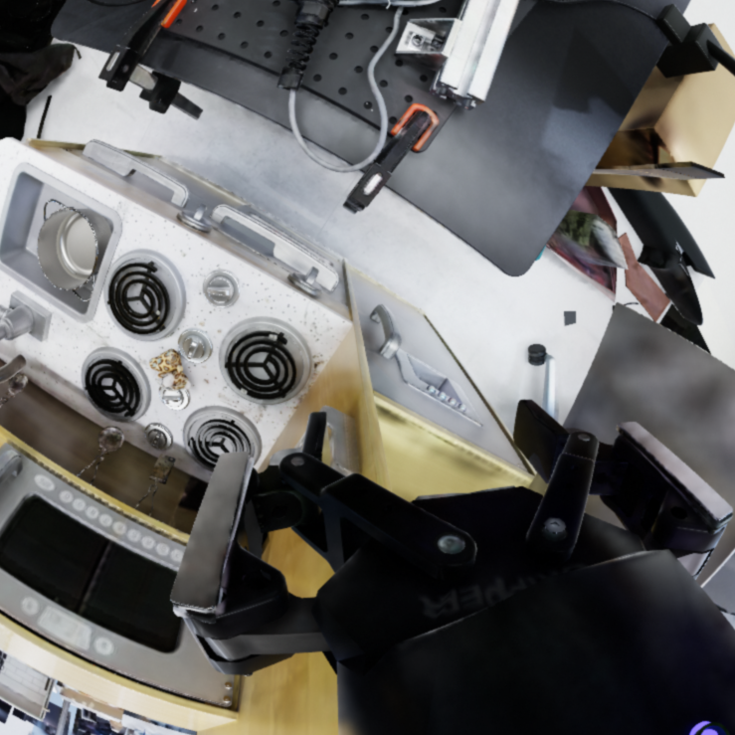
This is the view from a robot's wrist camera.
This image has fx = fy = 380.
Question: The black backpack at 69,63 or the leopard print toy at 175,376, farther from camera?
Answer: black backpack

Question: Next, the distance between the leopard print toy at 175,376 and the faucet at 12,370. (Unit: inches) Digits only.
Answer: 9.5

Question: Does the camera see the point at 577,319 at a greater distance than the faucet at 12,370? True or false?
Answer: True

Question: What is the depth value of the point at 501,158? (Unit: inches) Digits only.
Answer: 11.9

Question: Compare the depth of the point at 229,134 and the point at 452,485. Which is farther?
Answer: point at 229,134

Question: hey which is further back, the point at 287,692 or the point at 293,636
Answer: point at 287,692

